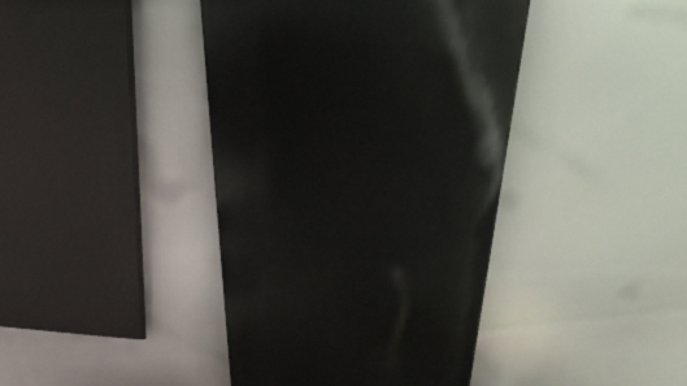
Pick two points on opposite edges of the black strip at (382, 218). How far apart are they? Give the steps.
Actual size ≈ 4.8 cm
Edges: (216, 218), (495, 218)
Apparent size = 495 - 216 = 279 px
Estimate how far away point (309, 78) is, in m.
0.087
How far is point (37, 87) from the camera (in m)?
0.087
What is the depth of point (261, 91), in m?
0.087
